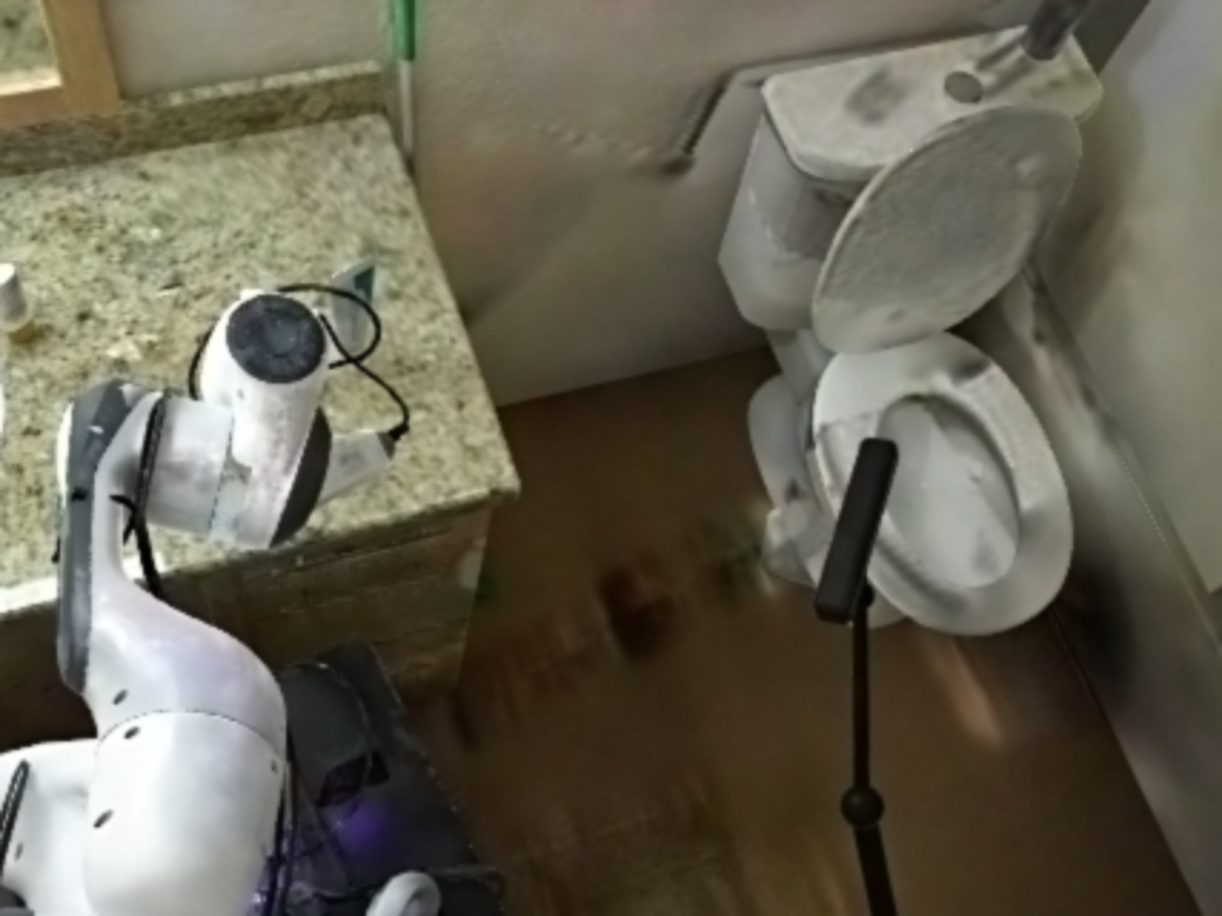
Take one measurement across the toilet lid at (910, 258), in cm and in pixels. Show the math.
Real size ≈ 50.1 cm
Endpoints: (824, 345), (1061, 109)
Size in pixels = √((1061 - 824)² + (345 - 109)²) = 334 px
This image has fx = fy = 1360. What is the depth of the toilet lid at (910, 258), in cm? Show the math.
Distance from the camera = focal length × real size / size in pixels = 1360 × 50.1 / 334 = 204.0 cm
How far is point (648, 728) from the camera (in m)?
2.409
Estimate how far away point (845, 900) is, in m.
2.338
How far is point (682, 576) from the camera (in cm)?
253.3
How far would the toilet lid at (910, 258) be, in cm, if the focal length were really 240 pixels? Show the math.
Distance from the camera = focal length × real size / size in pixels = 240 × 50.1 / 334 = 36.0 cm
